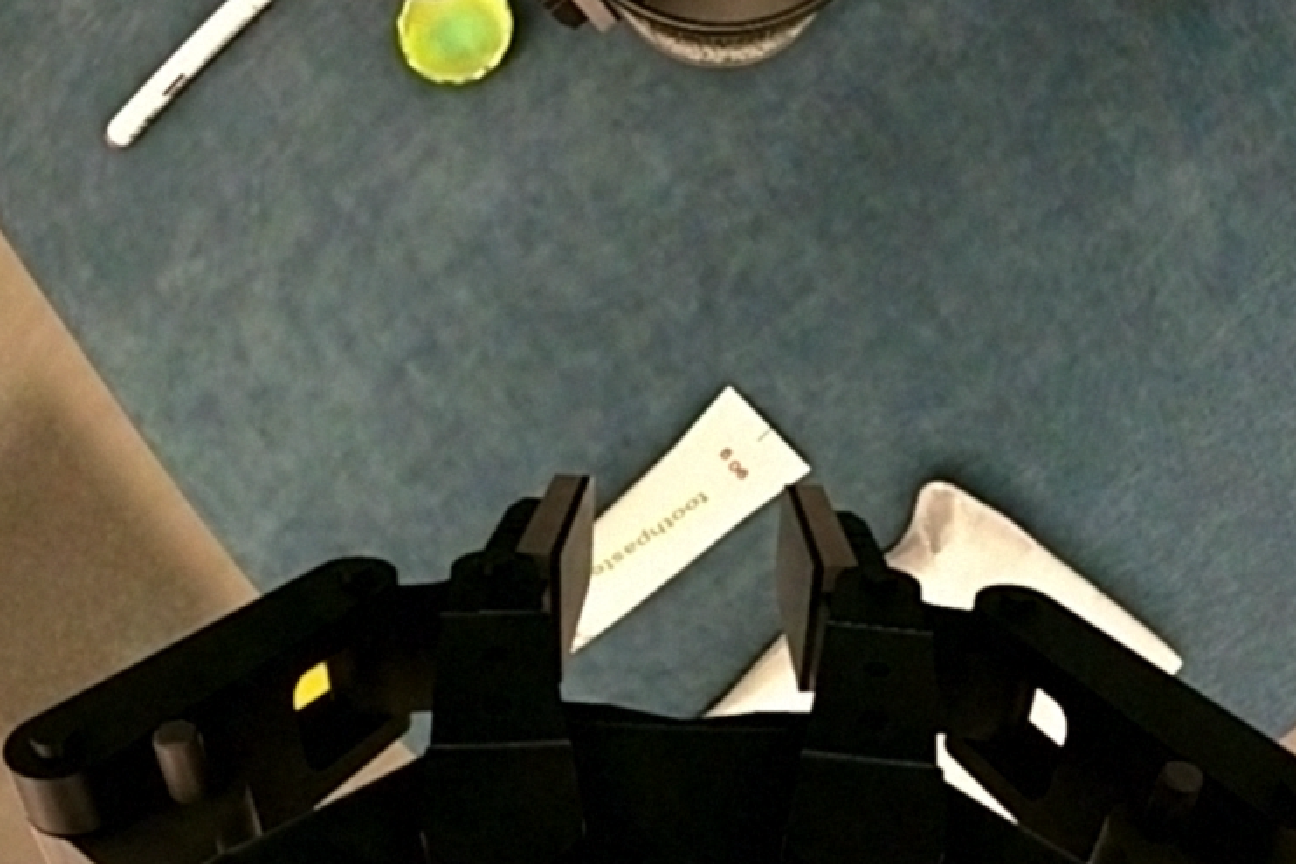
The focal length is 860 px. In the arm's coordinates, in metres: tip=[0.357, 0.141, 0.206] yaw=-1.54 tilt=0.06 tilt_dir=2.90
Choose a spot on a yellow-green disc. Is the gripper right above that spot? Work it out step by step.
Yellow-green disc: at (475, 9)
Spot straight below the gripper: (699, 291)
Offset right in the image ~ -0.100 m
Offset up in the image ~ 0.121 m
Image right, in the arm's axes = (cos(yaw), sin(yaw)) = (cos(-1.54), sin(-1.54)) = (0.031, -1.000)
Image up, in the arm's axes = (-sin(yaw), cos(yaw)) = (1.000, 0.031)
Move = offset right * image right + offset up * image up = -0.100 * (0.031, -1.000) + 0.121 * (1.000, 0.031) = (0.118, 0.104) m
New position = tip + move = (0.357, 0.141) + (0.118, 0.104) = (0.475, 0.245) m
Distance to move = sqrt(0.118**2 + 0.104**2) = 0.157 m
Lined up (within 0.02 m)? 0.157 >= 0.02, so no
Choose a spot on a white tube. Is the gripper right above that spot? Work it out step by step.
White tube: at (634, 561)
Spot straight below the gripper: (699, 291)
Offset right in the image ~ -0.024 m
Offset up in the image ~ -0.119 m
Image right, in the arm's axes = (cos(yaw), sin(yaw)) = (cos(-1.54), sin(-1.54)) = (0.031, -1.000)
Image up, in the arm's axes = (-sin(yaw), cos(yaw)) = (1.000, 0.031)
Move = offset right * image right + offset up * image up = -0.024 * (0.031, -1.000) + (-0.119) * (1.000, 0.031) = (-0.120, 0.020) m
New position = tip + move = (0.357, 0.141) + (-0.120, 0.020) = (0.237, 0.161) m
Distance to move = sqrt((-0.120)**2 + 0.020**2) = 0.122 m
Lined up (within 0.02 m)? 0.122 >= 0.02, so no
